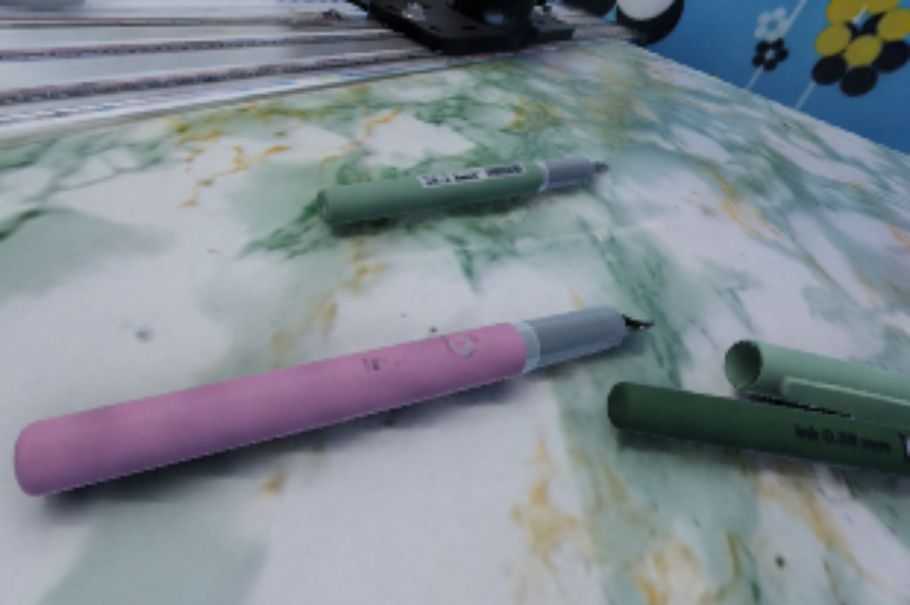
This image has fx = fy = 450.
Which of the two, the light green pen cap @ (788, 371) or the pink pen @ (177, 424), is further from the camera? The light green pen cap is farther.
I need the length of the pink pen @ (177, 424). I'd guess 11 cm.
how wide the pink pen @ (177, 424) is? My estimate is 1 cm.
